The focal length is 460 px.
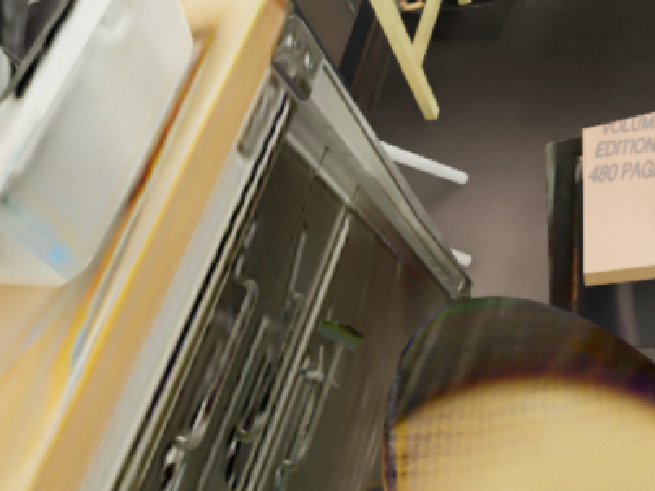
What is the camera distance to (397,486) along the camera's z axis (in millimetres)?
366

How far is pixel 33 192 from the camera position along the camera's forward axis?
349 mm

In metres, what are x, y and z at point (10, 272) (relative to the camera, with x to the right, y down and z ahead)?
(-0.248, 0.027, 0.400)

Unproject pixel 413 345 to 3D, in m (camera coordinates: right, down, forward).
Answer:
(0.079, 0.091, 0.391)

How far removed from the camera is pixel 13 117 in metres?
0.316

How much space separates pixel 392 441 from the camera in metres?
0.378

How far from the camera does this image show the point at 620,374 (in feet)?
1.073

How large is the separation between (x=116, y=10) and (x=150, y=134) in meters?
0.091

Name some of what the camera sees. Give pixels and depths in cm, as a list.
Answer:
- peach book [626,215]: 58.6 cm

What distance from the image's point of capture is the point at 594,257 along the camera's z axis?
0.584 meters

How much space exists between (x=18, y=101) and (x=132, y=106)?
0.094m

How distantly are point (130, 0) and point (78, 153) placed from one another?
0.123 metres

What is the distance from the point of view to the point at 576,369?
0.340 meters

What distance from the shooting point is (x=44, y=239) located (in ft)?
1.189
